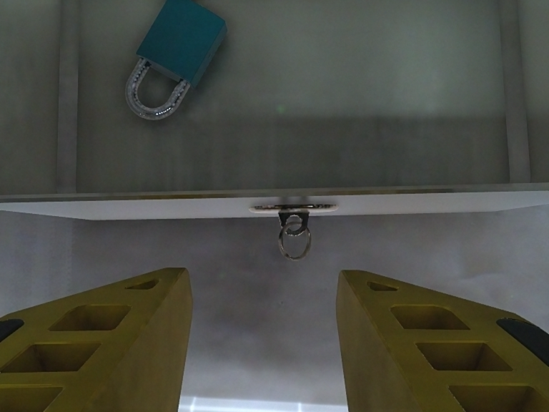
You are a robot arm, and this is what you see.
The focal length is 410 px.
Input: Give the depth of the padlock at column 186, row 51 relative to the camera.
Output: approximately 14.2 cm
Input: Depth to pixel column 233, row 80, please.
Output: approximately 15.4 cm
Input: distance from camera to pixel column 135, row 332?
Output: approximately 6.2 cm
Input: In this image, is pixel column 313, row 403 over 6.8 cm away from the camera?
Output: yes
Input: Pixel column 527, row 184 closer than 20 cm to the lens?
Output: yes
